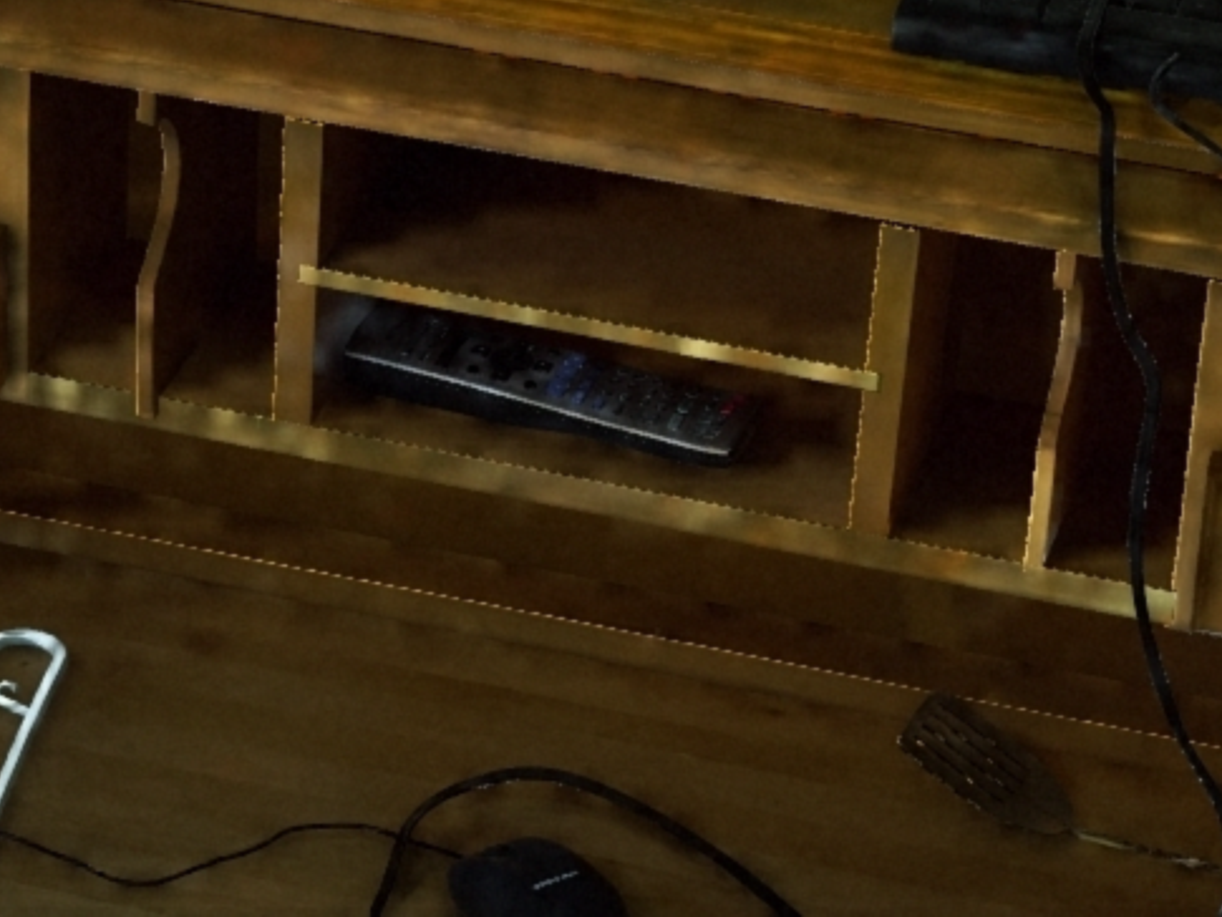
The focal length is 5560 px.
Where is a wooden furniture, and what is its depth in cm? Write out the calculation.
Location: (782, 162)
Opposite edges: (416, 138), (432, 45)
Span in the image = sqrt((432 - 416)**2 + (138 - 45)**2) = 94 px
Actual span ~ 4.2 cm
Distance from the camera = focal length * actual span / span in the image = 5560 * 4.2 / 94 = 248.4 cm
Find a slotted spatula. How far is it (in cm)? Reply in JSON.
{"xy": [1009, 779], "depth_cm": 257.9}
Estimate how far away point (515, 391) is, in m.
2.533
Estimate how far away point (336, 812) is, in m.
2.553
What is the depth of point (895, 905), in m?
2.512
